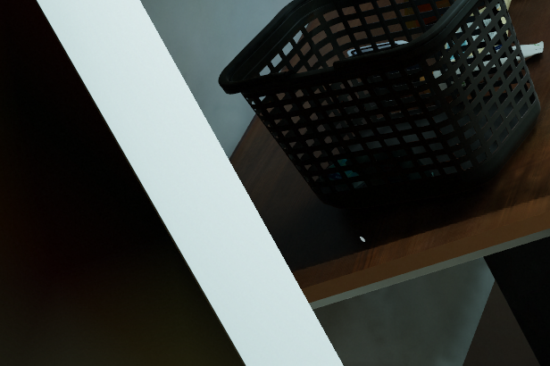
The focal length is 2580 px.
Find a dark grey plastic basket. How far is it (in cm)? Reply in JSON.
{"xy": [493, 127], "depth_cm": 385.2}
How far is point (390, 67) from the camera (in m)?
3.77
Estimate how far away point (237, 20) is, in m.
4.65
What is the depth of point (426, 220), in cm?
386.1
